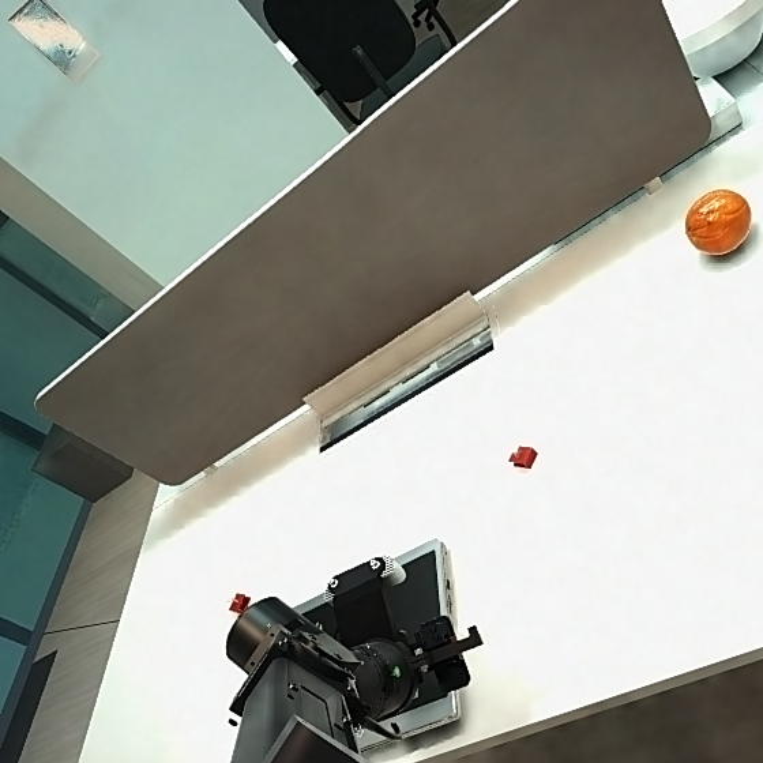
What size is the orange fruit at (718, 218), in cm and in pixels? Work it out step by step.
Actual size: about 7.7 cm
Edge pixels: (718, 189), (718, 254)
Size in the image = 254 - 189 = 65 px
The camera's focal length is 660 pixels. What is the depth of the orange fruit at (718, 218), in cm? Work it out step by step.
Distance = focal length * actual size / size in the image = 660 * 7.7 / 65 = 78.2 cm
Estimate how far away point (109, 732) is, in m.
1.092
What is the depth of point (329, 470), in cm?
112.3
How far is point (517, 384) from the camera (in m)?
0.948
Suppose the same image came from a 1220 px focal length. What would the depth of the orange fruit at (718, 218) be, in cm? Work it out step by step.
Distance = focal length * actual size / size in the image = 1220 * 7.7 / 65 = 144.5 cm
